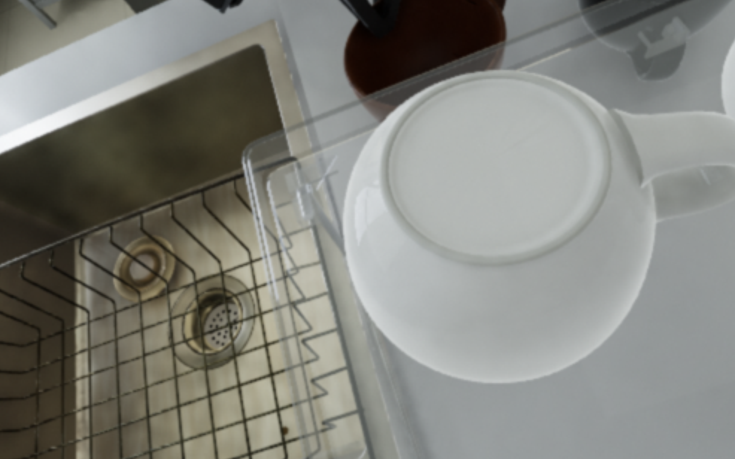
Who's farther from the camera here, point x=698, y=185 or point x=486, y=148? point x=698, y=185
Determine the distance from point x=510, y=115 to point x=445, y=48. A rough figure will do. about 10 inches
Depth-wise, point x=445, y=48 or point x=695, y=131: which comes first? point x=695, y=131
Report the point-to-point distance between point x=373, y=233 and the white mug at x=467, y=224. A rough figure will do. about 1 inch
The white mug at x=467, y=224 — depth? A rough figure will do. about 5 inches
please estimate depth for point x=412, y=164
A rough figure will do. about 5 inches
